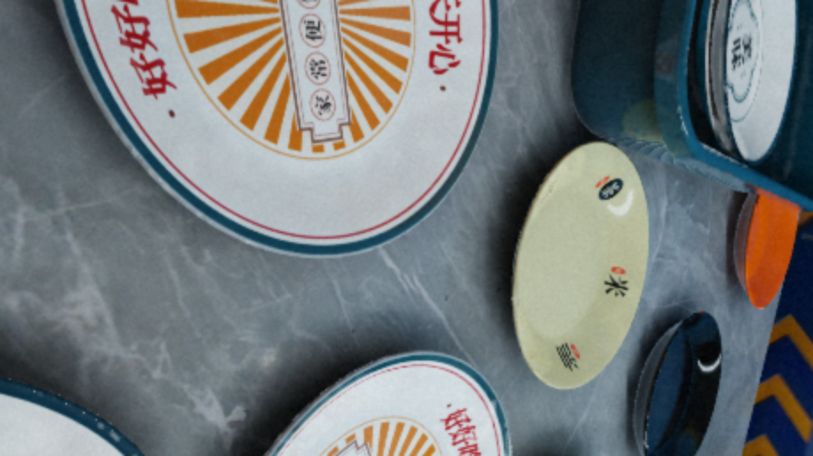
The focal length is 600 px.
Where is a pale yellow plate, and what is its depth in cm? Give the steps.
Location: (566, 306)
Opposite edges: (559, 388), (600, 141)
Span in pixels = √((600 - 559)² + (388 - 141)²) = 250 px
True span ≈ 14.6 cm
Depth = focal length × true span / span in pixels = 600 × 14.6 / 250 = 35.0 cm
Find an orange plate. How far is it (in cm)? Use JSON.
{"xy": [757, 258], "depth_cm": 62.9}
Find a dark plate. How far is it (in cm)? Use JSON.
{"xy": [668, 402], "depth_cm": 52.5}
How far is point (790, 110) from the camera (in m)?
0.540
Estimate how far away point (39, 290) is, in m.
0.180
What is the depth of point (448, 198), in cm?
29.7
